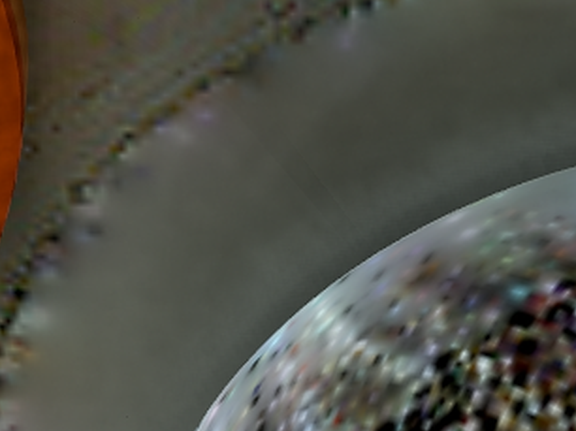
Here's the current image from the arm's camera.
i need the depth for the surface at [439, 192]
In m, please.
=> The camera is 0.180 m from the surface at [439, 192].
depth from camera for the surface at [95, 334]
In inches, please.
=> 7.7 in.
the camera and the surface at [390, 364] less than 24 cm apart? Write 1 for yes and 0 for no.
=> 1
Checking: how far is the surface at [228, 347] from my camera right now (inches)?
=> Depth: 7.7 in.
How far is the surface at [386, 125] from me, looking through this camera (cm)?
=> Somewhere near 17.4 cm.
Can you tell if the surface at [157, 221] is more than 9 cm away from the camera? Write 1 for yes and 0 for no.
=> 1
